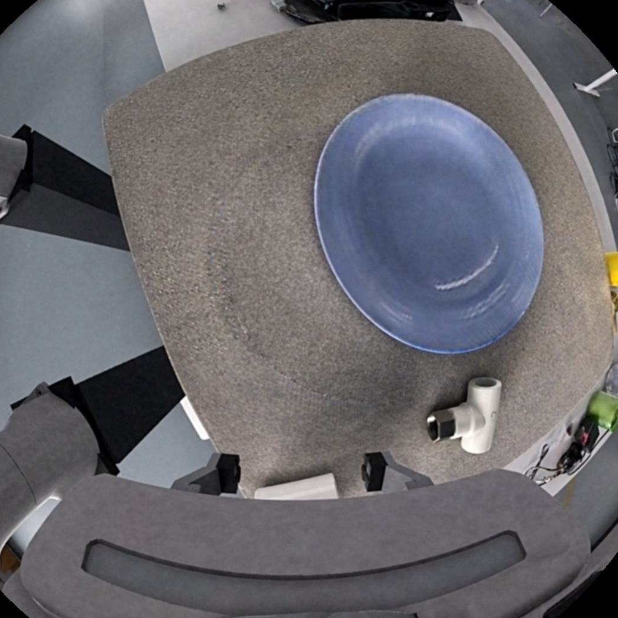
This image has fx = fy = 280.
From where this photo was taken, how far away is the blue plate at [462, 247]? Reply in plain English.
Answer:
Seen from the camera, the blue plate at [462, 247] lies at a depth of 194mm.
What's the distance from my viewpoint to the white tee pipe at [474, 420]? Reply in plain English.
Answer:
The white tee pipe at [474, 420] appears at a camera distance of 180mm.
From the camera's point of view, is the spot at pixel [169, 278] or the tangled black electronics at [568, 458] farther away? Reply in plain English.
Answer:
Depth comparison of the tangled black electronics at [568, 458] and the spot at pixel [169, 278]: the farther is the tangled black electronics at [568, 458].
Estimate, in the real 3D scene, the distance from the white tee pipe at [474, 420] to the blue plate at [462, 247]. Reply in plain English.
Answer:
Measured point to point, the white tee pipe at [474, 420] and the blue plate at [462, 247] are 135mm apart.
